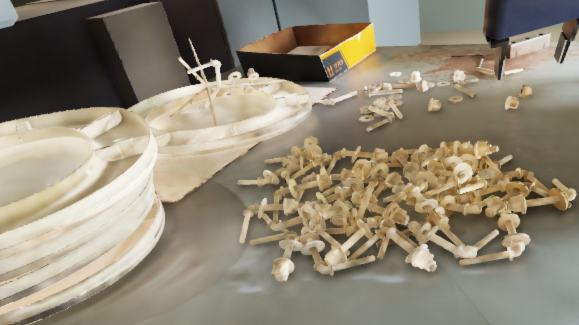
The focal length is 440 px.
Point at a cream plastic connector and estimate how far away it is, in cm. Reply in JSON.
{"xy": [334, 259], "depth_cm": 48.8}
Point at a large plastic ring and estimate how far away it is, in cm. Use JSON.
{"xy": [87, 176], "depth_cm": 51.7}
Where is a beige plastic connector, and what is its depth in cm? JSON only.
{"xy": [293, 206], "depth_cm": 59.1}
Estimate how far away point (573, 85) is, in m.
0.839
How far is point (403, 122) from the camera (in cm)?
81.0
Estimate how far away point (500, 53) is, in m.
0.656
